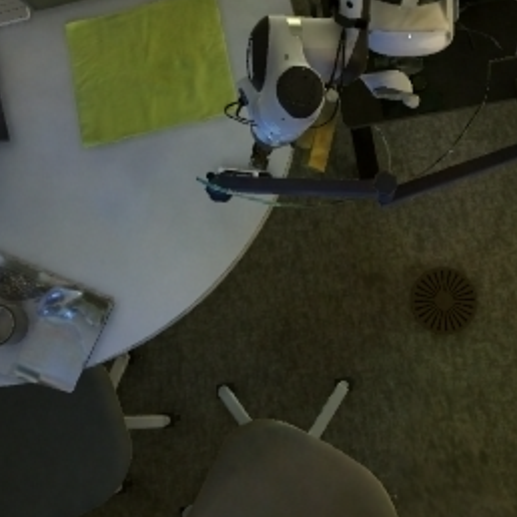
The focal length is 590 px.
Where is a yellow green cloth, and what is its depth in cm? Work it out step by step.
Location: (139, 55)
Edges: (74, 84), (226, 49)
Span in pixels = sqrt((226 - 74)**2 + (84 - 49)**2) = 156 px
Physical span ~ 35.6 cm
Depth = focal length * physical span / span in pixels = 590 * 35.6 / 156 = 134.6 cm
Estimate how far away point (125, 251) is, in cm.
127.1
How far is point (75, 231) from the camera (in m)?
1.282
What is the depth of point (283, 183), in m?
0.786
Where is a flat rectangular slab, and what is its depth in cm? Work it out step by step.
Location: (55, 337)
Edges: (7, 374), (48, 274)
Span in pixels = sqrt((48 - 7)**2 + (374 - 274)**2) = 108 px
Physical span ~ 21.5 cm
Depth = focal length * physical span / span in pixels = 590 * 21.5 / 108 = 117.5 cm
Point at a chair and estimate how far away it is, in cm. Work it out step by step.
Location: (281, 477)
Edges: (202, 485), (382, 485)
Span in pixels = 382 - 202 = 180 px
Physical span ~ 43.0 cm
Depth = focal length * physical span / span in pixels = 590 * 43.0 / 180 = 140.9 cm
